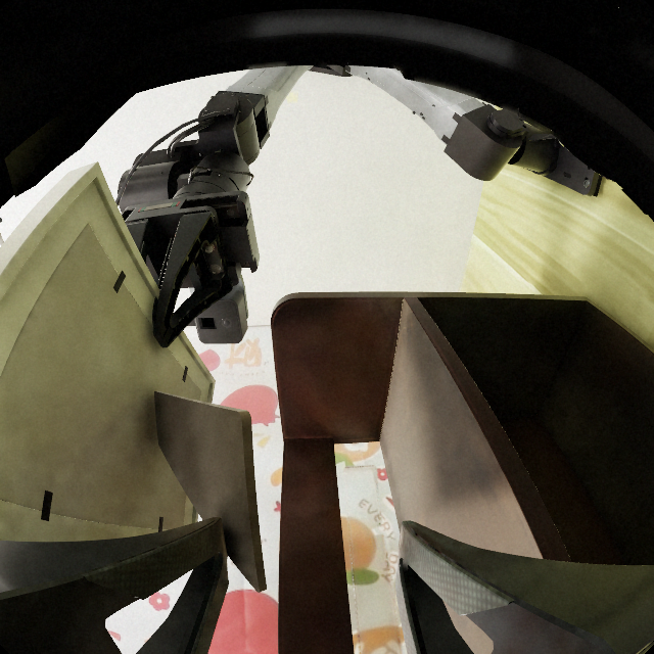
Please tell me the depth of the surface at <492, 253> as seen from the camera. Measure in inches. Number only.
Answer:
20.9
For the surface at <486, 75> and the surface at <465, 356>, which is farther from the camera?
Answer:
surface at <465, 356>
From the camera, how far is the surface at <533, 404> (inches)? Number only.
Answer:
14.6
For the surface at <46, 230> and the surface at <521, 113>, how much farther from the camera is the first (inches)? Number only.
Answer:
2.4
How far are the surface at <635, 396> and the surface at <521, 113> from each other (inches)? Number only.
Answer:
14.9
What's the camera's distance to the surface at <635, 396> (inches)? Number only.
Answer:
8.2
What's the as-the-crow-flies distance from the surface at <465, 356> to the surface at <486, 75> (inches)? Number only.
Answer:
13.3
